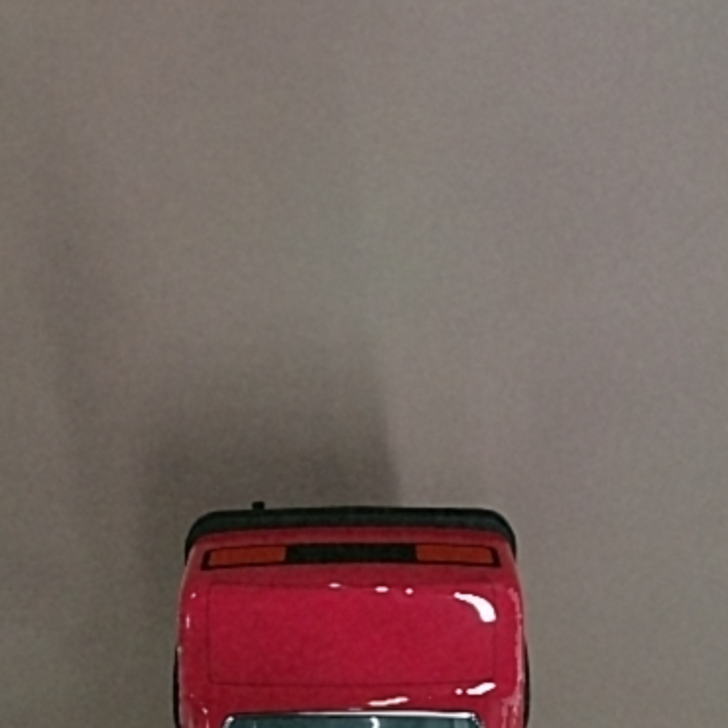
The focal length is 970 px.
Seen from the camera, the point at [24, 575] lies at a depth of 199 mm.
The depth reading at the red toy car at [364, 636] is 123 mm.
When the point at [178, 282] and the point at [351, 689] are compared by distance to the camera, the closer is the point at [351, 689].
